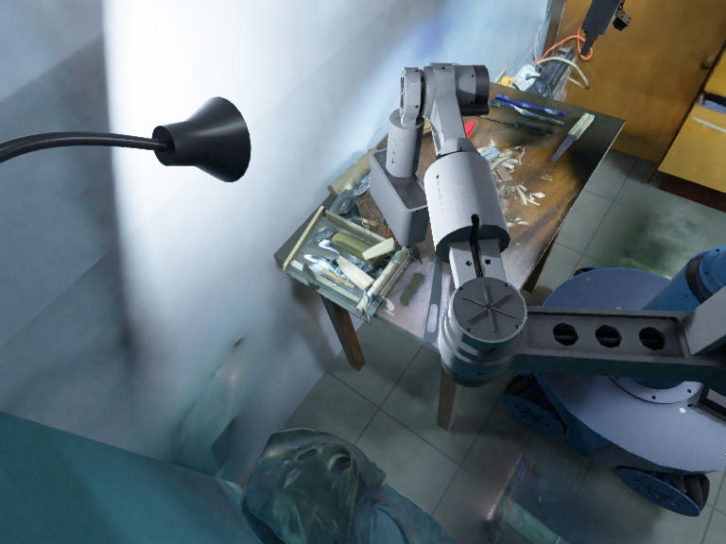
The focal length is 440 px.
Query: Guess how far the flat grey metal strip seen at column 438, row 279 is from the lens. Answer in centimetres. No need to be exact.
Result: ~83cm
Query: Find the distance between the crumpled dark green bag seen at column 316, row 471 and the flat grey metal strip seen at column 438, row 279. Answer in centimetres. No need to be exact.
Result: ~53cm
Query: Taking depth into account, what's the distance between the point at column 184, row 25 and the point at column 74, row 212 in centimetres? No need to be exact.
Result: ~28cm
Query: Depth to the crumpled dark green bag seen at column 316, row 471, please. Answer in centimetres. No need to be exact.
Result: ~99cm
